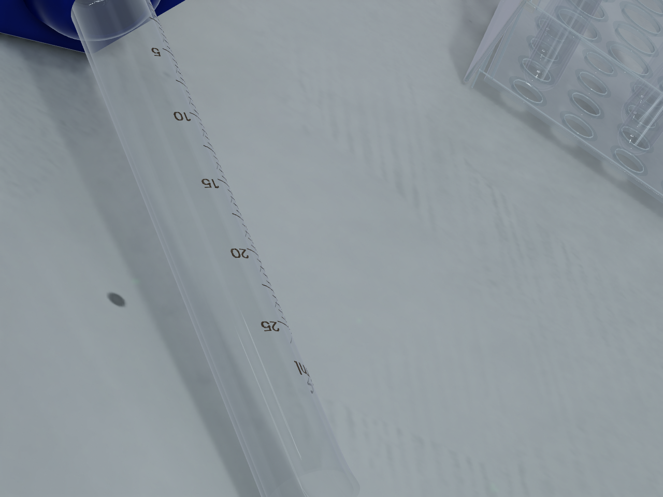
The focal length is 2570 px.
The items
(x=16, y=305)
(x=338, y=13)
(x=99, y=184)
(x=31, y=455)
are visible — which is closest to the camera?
(x=31, y=455)

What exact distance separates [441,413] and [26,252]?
0.366 ft

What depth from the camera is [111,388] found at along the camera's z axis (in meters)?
0.547

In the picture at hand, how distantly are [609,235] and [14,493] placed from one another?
0.940ft

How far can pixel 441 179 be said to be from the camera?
27.98 inches

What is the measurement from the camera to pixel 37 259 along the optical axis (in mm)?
569

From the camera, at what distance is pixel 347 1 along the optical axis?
0.768 m

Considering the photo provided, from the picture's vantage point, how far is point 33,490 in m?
0.505

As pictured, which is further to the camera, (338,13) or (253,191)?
(338,13)

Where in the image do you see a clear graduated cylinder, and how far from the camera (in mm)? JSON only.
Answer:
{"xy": [292, 459], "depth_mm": 533}

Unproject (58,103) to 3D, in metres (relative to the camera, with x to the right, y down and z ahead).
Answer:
(-0.067, -0.035, 0.626)

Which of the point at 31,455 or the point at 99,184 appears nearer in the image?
the point at 31,455

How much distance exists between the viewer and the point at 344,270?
0.642 meters

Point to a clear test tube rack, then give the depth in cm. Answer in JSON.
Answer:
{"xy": [607, 144], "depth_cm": 77.7}

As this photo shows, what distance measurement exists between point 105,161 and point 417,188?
0.370 ft

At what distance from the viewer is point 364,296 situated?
0.637 m

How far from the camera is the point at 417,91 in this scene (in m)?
0.746

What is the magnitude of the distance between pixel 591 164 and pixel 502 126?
1.30 inches

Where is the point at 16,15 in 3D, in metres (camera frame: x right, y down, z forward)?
(-0.077, -0.057, 0.631)
